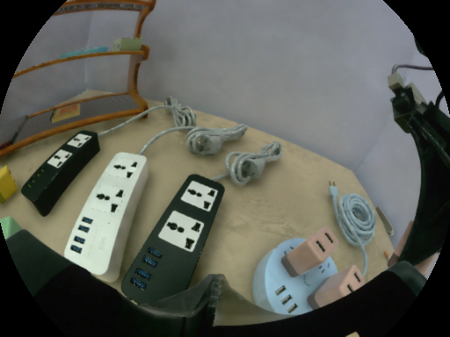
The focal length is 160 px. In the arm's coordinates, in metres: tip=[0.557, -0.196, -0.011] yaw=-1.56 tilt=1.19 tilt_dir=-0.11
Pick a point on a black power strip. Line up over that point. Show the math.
Black power strip: at (191, 227)
Where the gripper would land: (203, 282)
Gap right in the image: about -0.021 m
Gap up in the image: about 0.045 m
Image right, in the arm's axes = (cos(yaw), sin(yaw)) = (cos(-1.56), sin(-1.56)) = (0.011, -1.000)
Image up, in the arm's axes = (-sin(yaw), cos(yaw)) = (1.000, 0.011)
Move = gap right * image right + gap up * image up = -0.021 * (0.011, -1.000) + 0.045 * (1.000, 0.011) = (0.045, 0.021) m
Target = tip + move = (0.557, -0.196) + (0.045, 0.021) = (0.602, -0.175) m
Distance to move = sqrt(0.045^2 + 0.021^2) = 0.050 m
Lined up before the move (within 0.02 m)? 0.050 >= 0.02, so no
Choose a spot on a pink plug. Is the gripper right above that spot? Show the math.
Pink plug: at (305, 261)
Where the gripper would land: (203, 282)
Gap right in the image: about 0.077 m
Gap up in the image: about 0.005 m
Image right, in the arm's axes = (cos(yaw), sin(yaw)) = (cos(-1.56), sin(-1.56)) = (0.011, -1.000)
Image up, in the arm's axes = (-sin(yaw), cos(yaw)) = (1.000, 0.011)
Move = gap right * image right + gap up * image up = 0.077 * (0.011, -1.000) + 0.005 * (1.000, 0.011) = (0.006, -0.077) m
Target = tip + move = (0.557, -0.196) + (0.006, -0.077) = (0.563, -0.273) m
Distance to move = sqrt(0.006^2 + (-0.077)^2) = 0.077 m
Lined up (within 0.02 m)? 0.077 >= 0.02, so no
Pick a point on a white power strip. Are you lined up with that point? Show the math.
White power strip: at (110, 207)
Where the gripper would land: (203, 282)
Gap right in the image: about -0.105 m
Gap up in the image: about 0.044 m
Image right, in the arm's axes = (cos(yaw), sin(yaw)) = (cos(-1.56), sin(-1.56)) = (0.011, -1.000)
Image up, in the arm's axes = (-sin(yaw), cos(yaw)) = (1.000, 0.011)
Move = gap right * image right + gap up * image up = -0.105 * (0.011, -1.000) + 0.044 * (1.000, 0.011) = (0.043, 0.105) m
Target = tip + move = (0.557, -0.196) + (0.043, 0.105) = (0.600, -0.091) m
Distance to move = sqrt(0.043^2 + 0.105^2) = 0.113 m
Lined up (within 0.02 m)? 0.113 >= 0.02, so no
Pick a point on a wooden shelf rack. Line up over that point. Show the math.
Wooden shelf rack: at (123, 104)
Where the gripper would land: (203, 282)
Gap right in the image: about -0.251 m
Gap up in the image: about 0.324 m
Image right, in the arm's axes = (cos(yaw), sin(yaw)) = (cos(-1.56), sin(-1.56)) = (0.011, -1.000)
Image up, in the arm's axes = (-sin(yaw), cos(yaw)) = (1.000, 0.011)
Move = gap right * image right + gap up * image up = -0.251 * (0.011, -1.000) + 0.324 * (1.000, 0.011) = (0.321, 0.255) m
Target = tip + move = (0.557, -0.196) + (0.321, 0.255) = (0.878, 0.059) m
Distance to move = sqrt(0.321^2 + 0.255^2) = 0.410 m
Lined up before the move (within 0.02 m)? 0.410 >= 0.02, so no
